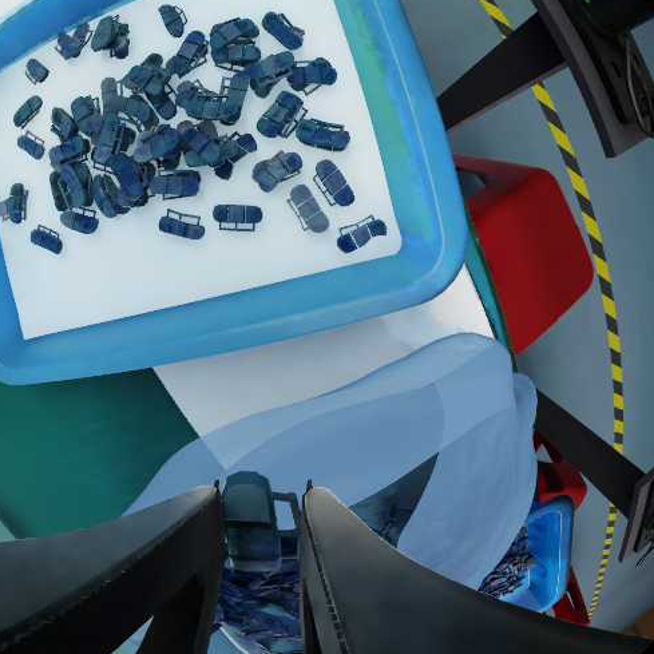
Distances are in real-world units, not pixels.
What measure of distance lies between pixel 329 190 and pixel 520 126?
1.017m

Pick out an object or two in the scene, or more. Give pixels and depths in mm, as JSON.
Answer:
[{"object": "white liner", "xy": [210, 266], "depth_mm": 199}, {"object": "blue tray", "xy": [431, 179], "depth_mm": 161}]

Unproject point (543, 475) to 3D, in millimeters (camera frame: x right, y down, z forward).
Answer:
(504, 366, 706)

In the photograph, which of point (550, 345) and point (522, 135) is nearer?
point (522, 135)

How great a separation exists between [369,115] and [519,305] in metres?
0.463

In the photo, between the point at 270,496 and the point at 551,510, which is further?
the point at 551,510

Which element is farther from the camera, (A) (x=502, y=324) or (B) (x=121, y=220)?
(A) (x=502, y=324)

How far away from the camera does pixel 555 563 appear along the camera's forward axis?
279 millimetres

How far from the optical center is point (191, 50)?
152 millimetres

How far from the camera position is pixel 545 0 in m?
0.159

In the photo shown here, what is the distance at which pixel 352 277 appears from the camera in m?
0.191

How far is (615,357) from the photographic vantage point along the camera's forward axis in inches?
43.82

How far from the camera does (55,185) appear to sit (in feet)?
0.561

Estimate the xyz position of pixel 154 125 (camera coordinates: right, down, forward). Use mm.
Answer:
(-99, -113, 168)

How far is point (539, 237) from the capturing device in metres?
0.502

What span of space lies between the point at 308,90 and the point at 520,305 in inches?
19.41

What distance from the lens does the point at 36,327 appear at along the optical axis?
0.199 m

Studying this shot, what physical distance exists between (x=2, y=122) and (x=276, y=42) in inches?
8.36
